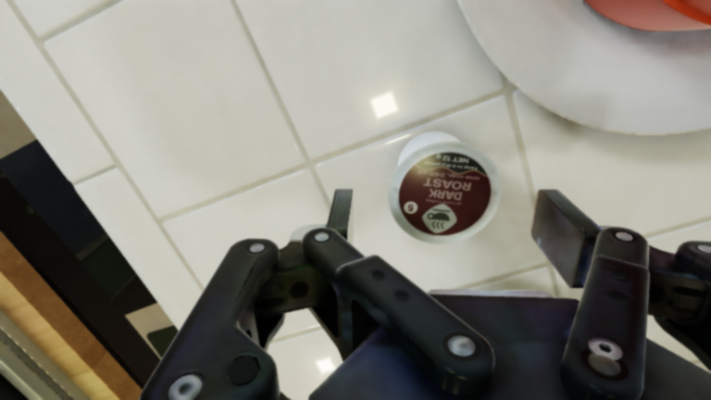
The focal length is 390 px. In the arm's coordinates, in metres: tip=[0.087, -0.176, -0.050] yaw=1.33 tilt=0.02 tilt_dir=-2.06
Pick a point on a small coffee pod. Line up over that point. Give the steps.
Small coffee pod: at (454, 177)
Going straight down, the gripper lands at: (436, 195)
Gap right in the image ≈ 0.007 m
Gap up in the image ≈ 0.009 m
Image right, in the arm's axes = (cos(yaw), sin(yaw)) = (cos(1.33), sin(1.33)) = (0.238, 0.971)
Image up, in the arm's axes = (-sin(yaw), cos(yaw)) = (-0.971, 0.238)
Move = gap right · image right + gap up · image up = 0.007 · (0.238, 0.971) + 0.009 · (-0.971, 0.238) = (-0.007, 0.009) m
Target = tip + move = (0.087, -0.176) + (-0.007, 0.009) = (0.080, -0.167) m
Distance to move = √((-0.007)² + 0.009²) = 0.011 m
Lined up already (within 0.02 m)? 0.011 < 0.02, so yes
